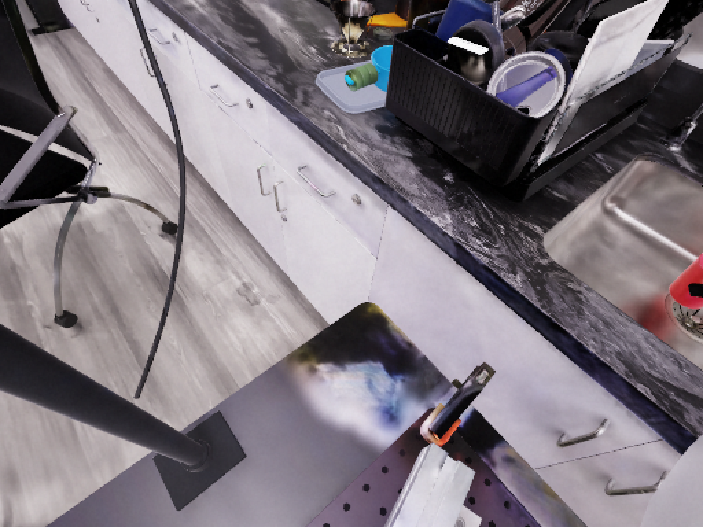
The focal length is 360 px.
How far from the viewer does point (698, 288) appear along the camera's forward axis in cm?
59.1

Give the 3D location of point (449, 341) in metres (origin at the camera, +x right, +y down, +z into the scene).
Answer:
(0.189, 0.150, 0.689)

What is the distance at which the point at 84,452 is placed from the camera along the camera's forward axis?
3.564 feet

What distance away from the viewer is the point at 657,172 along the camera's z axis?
696 millimetres

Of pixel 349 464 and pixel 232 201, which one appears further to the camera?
pixel 232 201

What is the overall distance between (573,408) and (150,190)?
187.3cm

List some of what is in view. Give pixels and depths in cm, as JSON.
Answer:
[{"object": "red cup", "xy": [694, 302], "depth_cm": 61.8}, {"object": "office chair", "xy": [25, 98], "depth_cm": 107.3}, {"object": "dish rack", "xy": [617, 107], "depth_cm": 58.7}, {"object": "kitchen drawer", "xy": [250, 113], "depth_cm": 88.4}, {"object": "white cabinet door", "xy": [261, 216], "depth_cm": 124.4}, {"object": "cutlery caddy", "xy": [422, 87], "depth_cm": 53.9}]

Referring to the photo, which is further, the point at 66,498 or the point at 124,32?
the point at 124,32

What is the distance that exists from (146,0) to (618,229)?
140.8cm

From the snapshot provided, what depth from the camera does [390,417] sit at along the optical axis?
41.5 centimetres

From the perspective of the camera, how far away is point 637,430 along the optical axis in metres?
0.447

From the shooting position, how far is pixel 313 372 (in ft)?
1.442

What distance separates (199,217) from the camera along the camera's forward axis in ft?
5.442

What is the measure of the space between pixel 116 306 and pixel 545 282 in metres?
1.472

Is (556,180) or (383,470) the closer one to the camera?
(383,470)

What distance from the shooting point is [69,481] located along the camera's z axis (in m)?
1.042

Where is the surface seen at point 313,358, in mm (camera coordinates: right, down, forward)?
(-48, 120, 449)

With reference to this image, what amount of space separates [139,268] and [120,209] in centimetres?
37.9
